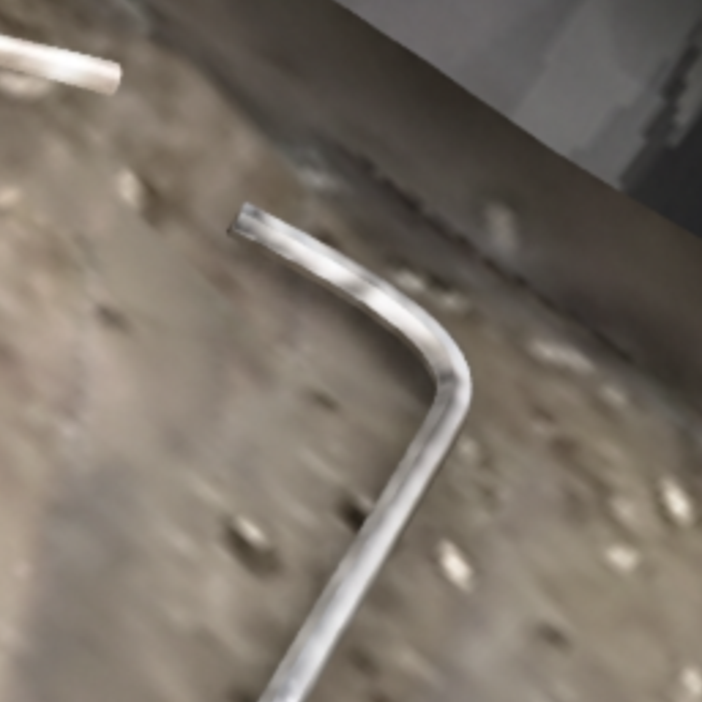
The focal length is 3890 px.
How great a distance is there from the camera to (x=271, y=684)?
0.480 meters

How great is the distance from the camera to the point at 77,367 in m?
0.509

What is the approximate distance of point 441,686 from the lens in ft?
1.646

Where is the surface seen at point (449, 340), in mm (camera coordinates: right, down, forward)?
(14, -2, 541)

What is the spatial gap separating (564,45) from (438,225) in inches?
1.31

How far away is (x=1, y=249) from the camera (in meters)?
0.517

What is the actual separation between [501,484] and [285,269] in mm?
44

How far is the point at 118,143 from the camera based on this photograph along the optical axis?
1.783 ft

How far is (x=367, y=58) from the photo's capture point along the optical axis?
22.64 inches

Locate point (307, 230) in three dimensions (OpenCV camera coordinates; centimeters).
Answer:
(-0.6, -1.7, 55.4)

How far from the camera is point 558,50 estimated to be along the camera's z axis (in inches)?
22.47

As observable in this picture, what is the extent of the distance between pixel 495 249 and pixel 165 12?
0.059 metres

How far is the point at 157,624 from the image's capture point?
1.590ft

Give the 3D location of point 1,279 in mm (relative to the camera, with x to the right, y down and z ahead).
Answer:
(-46, -9, 513)

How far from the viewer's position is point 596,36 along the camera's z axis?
567 mm
